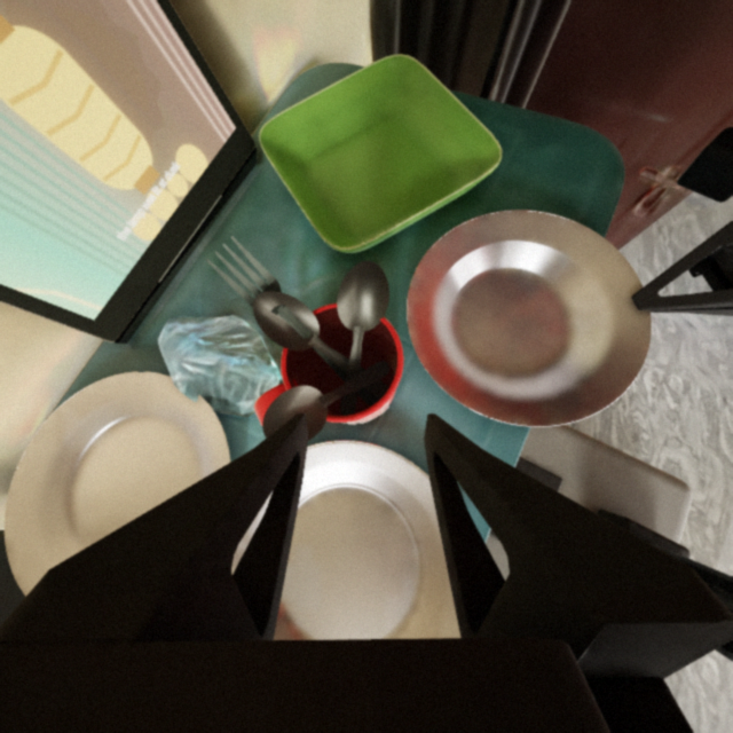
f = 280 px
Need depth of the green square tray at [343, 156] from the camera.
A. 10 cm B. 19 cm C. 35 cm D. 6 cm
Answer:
C
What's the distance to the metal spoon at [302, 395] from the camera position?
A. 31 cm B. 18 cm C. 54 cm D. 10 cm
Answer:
B
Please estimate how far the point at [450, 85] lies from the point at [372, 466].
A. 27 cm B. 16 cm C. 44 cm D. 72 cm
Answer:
D
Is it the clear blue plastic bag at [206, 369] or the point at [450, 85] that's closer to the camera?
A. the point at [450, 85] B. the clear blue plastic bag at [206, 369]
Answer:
B
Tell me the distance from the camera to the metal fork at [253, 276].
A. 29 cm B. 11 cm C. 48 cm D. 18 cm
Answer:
D
